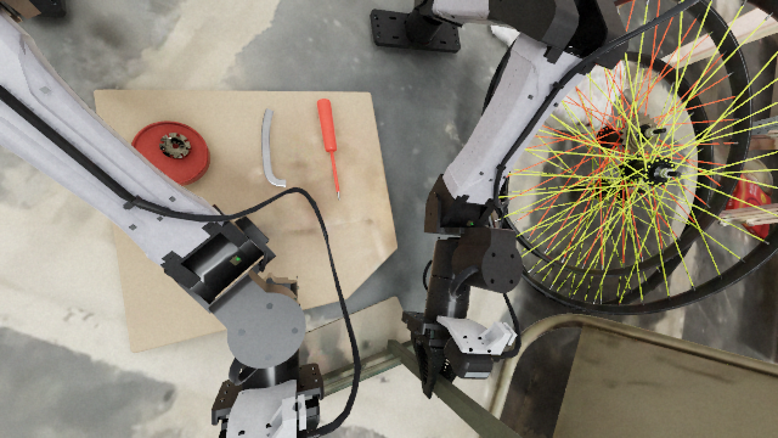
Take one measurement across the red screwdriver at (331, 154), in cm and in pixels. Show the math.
True size ≈ 17.5 cm
Edges: (322, 98), (339, 200)
Size in pixels = √((339 − 322)² + (200 − 98)²) = 103 px
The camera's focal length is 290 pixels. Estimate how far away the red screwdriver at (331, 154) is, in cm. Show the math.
Distance from the camera = focal length × true size / size in pixels = 290 × 17.5 / 103 = 49.3 cm
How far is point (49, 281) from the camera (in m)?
0.389
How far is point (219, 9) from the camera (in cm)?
49.6
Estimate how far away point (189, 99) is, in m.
0.445
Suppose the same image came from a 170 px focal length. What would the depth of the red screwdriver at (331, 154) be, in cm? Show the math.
Distance from the camera = focal length × true size / size in pixels = 170 × 17.5 / 103 = 28.9 cm
